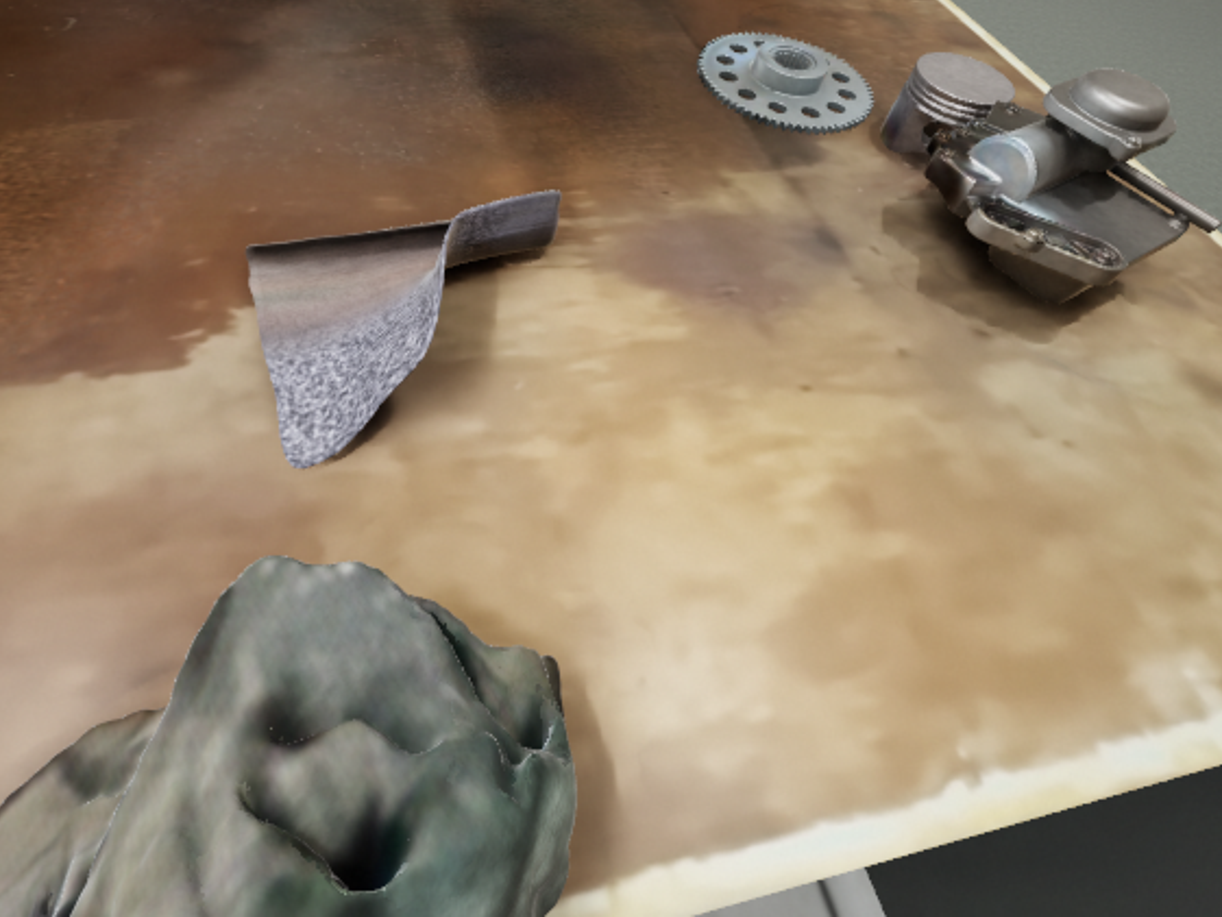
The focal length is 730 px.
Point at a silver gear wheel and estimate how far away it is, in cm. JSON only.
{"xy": [798, 88], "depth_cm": 41.7}
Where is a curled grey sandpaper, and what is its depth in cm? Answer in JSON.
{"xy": [375, 310], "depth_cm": 28.0}
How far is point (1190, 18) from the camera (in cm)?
70.0
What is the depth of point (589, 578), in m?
0.230
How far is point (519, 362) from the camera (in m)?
0.281
